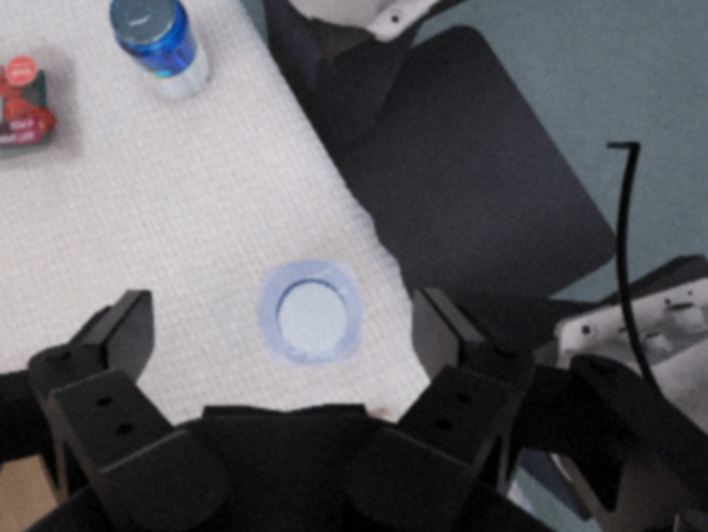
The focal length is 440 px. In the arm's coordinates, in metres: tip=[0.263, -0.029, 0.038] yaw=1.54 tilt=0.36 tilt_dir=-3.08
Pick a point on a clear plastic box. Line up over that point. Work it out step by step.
Clear plastic box: at (25, 71)
Where the gripper would land: (287, 300)
Gap right in the picture ≈ -0.248 m
Gap up in the picture ≈ 0.201 m
Picture right, in the arm's axes = (cos(yaw), sin(yaw)) = (cos(1.54), sin(1.54)) = (0.031, 1.000)
Picture up, in the arm's axes = (-sin(yaw), cos(yaw)) = (-1.000, 0.031)
Move = gap right × picture right + gap up × picture up = -0.248 × (0.031, 1.000) + 0.201 × (-1.000, 0.031) = (-0.209, -0.242) m
Target = tip + move = (0.263, -0.029) + (-0.209, -0.242) = (0.054, -0.271) m
Distance to move = √((-0.209)² + (-0.242)²) = 0.320 m
Lined up before moving (within 0.02 m)? 0.320 ≥ 0.02, so no
